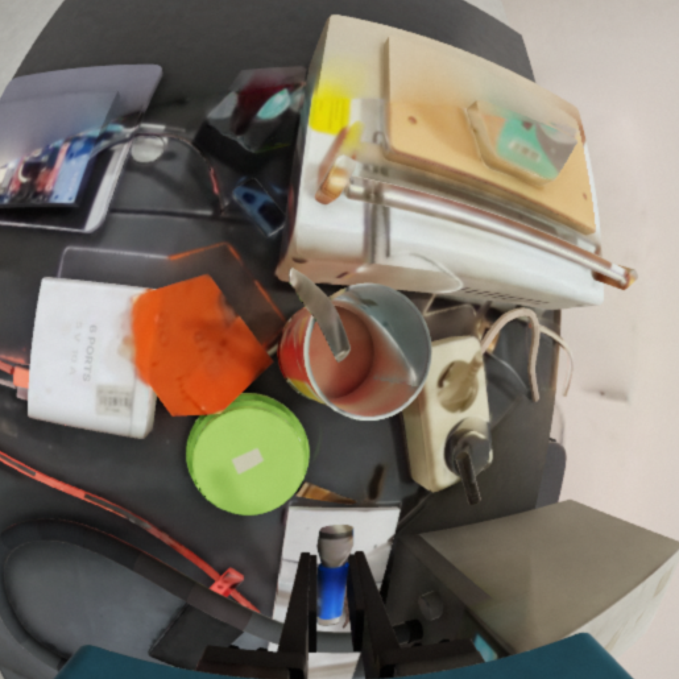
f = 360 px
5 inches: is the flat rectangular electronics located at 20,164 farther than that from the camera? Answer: yes
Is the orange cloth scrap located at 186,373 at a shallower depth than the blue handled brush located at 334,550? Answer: no
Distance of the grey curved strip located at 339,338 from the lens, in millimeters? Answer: Estimated at 182 millimeters.
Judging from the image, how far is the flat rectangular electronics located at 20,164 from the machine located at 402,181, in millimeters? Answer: Around 271 millimeters, point to point.
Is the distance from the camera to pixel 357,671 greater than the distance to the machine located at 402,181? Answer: yes
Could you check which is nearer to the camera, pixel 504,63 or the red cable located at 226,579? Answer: The red cable located at 226,579 is the nearer one.
